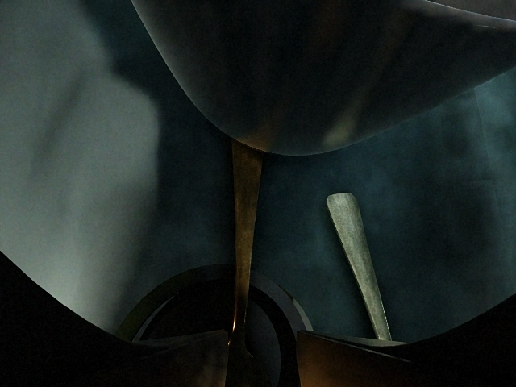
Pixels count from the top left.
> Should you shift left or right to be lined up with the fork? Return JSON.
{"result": "right"}
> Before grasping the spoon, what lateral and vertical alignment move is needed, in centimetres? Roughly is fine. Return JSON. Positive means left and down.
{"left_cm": 1, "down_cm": -6}
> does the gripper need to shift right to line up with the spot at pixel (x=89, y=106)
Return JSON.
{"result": false}
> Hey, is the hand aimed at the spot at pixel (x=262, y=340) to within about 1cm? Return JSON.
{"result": false}
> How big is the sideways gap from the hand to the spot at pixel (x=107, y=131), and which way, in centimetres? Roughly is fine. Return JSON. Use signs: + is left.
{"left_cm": 7}
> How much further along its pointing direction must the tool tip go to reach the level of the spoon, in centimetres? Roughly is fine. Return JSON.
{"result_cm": 5}
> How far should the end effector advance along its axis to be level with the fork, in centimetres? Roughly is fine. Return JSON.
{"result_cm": 3}
